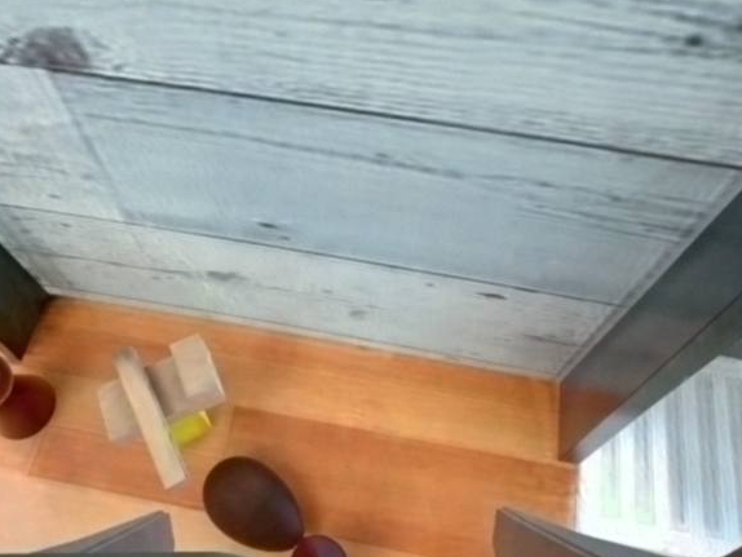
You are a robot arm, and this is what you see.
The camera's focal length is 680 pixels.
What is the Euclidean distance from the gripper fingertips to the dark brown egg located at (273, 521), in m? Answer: 0.208 m.
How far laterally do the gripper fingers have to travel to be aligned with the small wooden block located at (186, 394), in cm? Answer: Left 6.9 cm.
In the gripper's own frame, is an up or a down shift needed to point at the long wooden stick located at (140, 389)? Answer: Down.
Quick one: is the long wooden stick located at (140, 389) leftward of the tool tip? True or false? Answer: True.
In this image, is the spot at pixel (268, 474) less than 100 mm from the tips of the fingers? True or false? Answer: False.
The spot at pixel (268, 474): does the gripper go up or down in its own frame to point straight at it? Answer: Down.
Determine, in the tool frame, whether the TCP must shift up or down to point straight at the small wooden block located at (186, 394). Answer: Down.
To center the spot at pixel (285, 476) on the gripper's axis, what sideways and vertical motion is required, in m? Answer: Left 0.028 m / down 0.171 m.
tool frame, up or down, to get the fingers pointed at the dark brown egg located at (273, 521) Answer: Down.
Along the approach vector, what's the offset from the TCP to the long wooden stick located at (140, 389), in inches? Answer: 5.8 in.
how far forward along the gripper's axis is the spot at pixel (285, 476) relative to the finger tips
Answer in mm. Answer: 173 mm.
